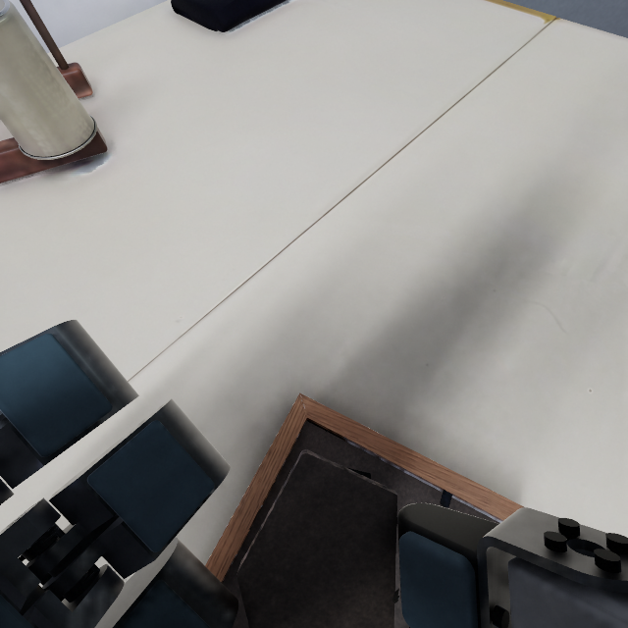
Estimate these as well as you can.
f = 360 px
Q1. Can you tell me whether the surface at (x=581, y=122) or the surface at (x=424, y=588) is closer to the camera?
A1. The surface at (x=424, y=588).

Q2. Range to the surface at (x=314, y=300) in inches? Roughly is fine.
A2. 9 in.

Q3. How far from the surface at (x=60, y=550) is the surface at (x=388, y=435) in inches? Roughly is fine.
A3. 6 in.

Q4. What's the camera's distance to the surface at (x=60, y=550) in inches? Roughly is fine.
A4. 3 in.

Q5. nearer the camera? the surface at (x=365, y=211) or the surface at (x=538, y=68)
A5. The surface at (x=365, y=211).

Q6. If you measured straight from the surface at (x=538, y=68) to the surface at (x=314, y=300) with a ruler, what would you get in inches? Roughly is fine.
A6. 14 in.

Q7. Any idea how far the surface at (x=365, y=211) is from the surface at (x=581, y=122) in inches? Roughly is fine.
A7. 9 in.

Q8. Range to the surface at (x=388, y=435) in inches? Roughly is fine.
A8. 8 in.

